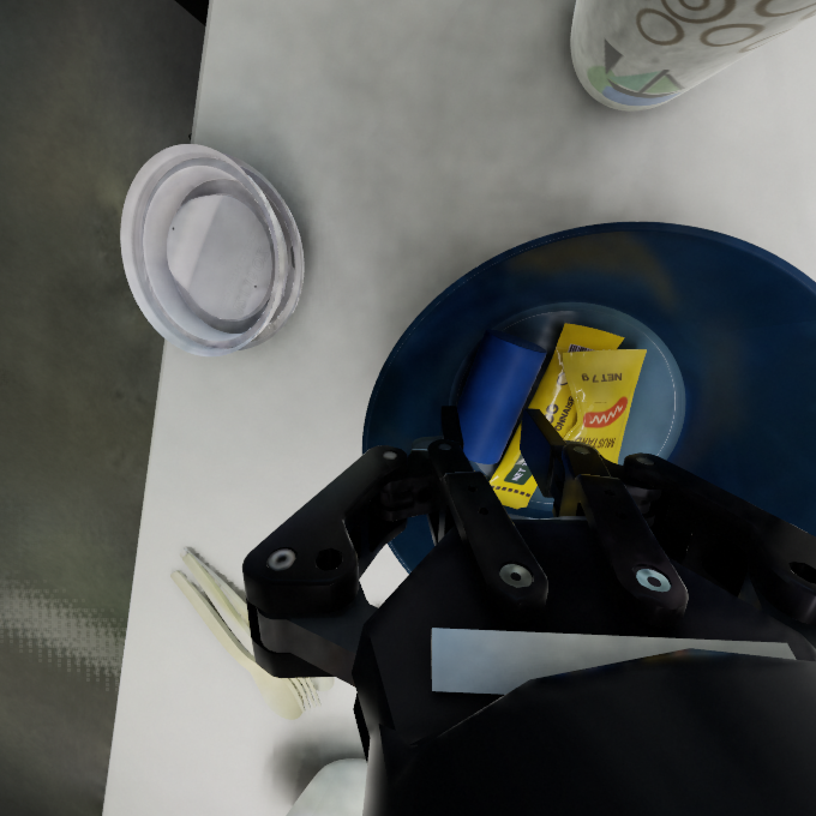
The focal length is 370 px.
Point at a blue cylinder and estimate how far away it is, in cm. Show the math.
Pixel: (503, 353)
Opposite edges: (464, 386), (521, 409)
Size in pixels = √((521 - 464)² + (409 - 386)²) = 61 px
True size ≈ 2.9 cm
Depth = focal length × true size / size in pixels = 370 × 2.9 / 61 = 17.6 cm
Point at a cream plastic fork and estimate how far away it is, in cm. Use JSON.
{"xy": [202, 575], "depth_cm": 26.3}
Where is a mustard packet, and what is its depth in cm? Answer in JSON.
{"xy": [603, 406], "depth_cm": 17.8}
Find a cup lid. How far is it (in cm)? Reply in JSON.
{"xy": [198, 292], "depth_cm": 19.4}
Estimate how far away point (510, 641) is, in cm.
6.0
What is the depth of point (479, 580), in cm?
7.2
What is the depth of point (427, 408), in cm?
18.1
